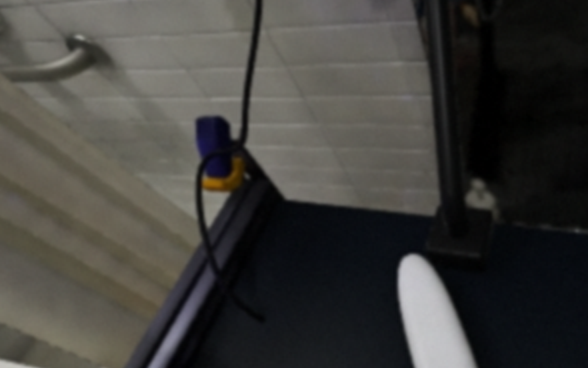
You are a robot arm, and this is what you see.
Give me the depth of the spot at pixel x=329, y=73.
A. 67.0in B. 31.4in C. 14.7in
B. 31.4in
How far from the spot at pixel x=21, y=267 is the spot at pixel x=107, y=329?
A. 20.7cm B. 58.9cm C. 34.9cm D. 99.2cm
A. 20.7cm
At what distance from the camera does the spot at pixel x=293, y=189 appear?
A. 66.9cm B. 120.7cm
B. 120.7cm
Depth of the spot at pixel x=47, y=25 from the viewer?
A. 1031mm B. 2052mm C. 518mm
A. 1031mm
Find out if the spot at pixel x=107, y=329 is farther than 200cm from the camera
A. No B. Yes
A. No
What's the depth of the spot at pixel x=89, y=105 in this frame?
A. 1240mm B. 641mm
A. 1240mm
